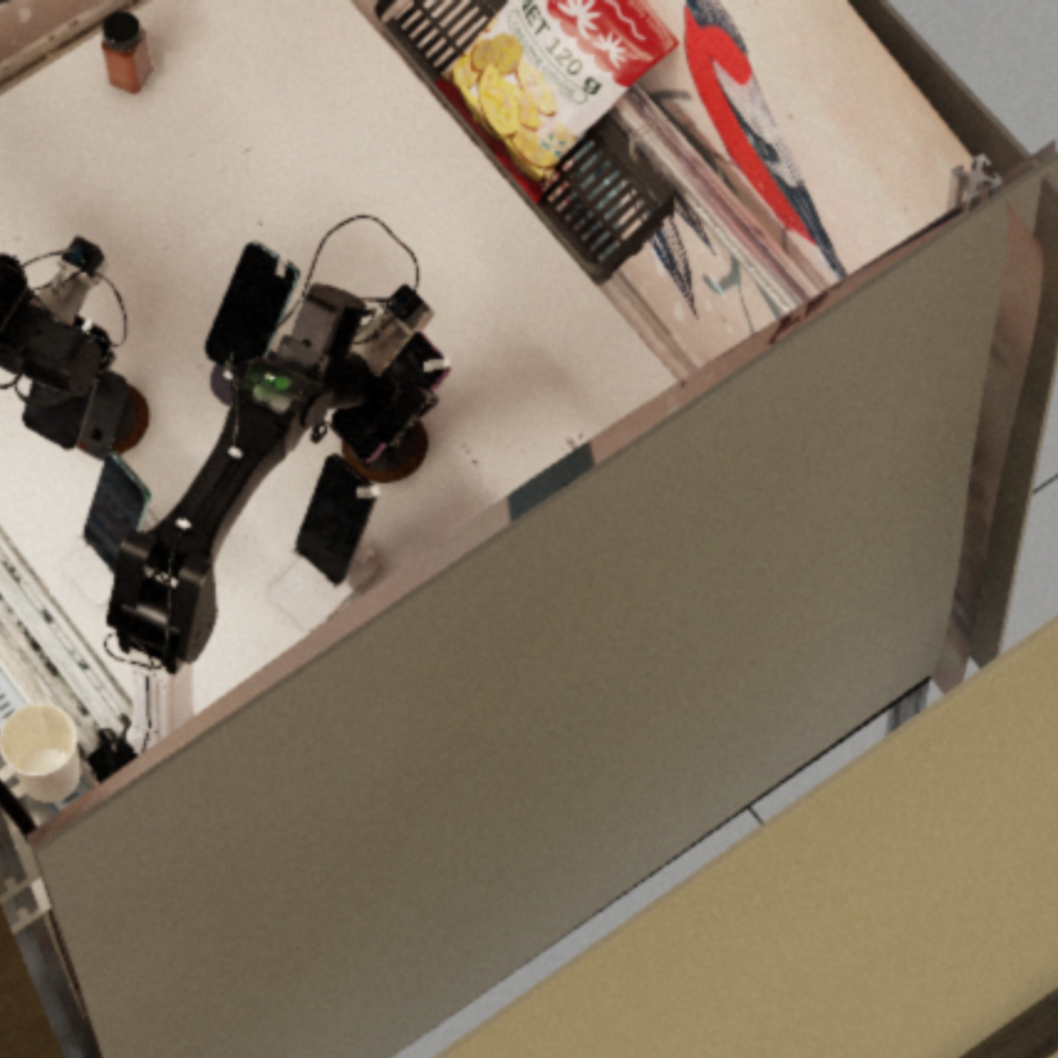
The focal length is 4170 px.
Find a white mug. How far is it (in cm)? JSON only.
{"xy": [23, 744], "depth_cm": 439.9}
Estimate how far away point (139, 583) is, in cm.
403.0
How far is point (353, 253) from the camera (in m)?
4.691
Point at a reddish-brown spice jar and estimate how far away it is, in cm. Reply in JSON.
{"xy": [127, 75], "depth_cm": 475.0}
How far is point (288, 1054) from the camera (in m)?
4.166
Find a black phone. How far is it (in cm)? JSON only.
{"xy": [343, 481], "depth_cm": 439.2}
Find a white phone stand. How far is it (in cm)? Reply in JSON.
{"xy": [313, 600], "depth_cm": 450.3}
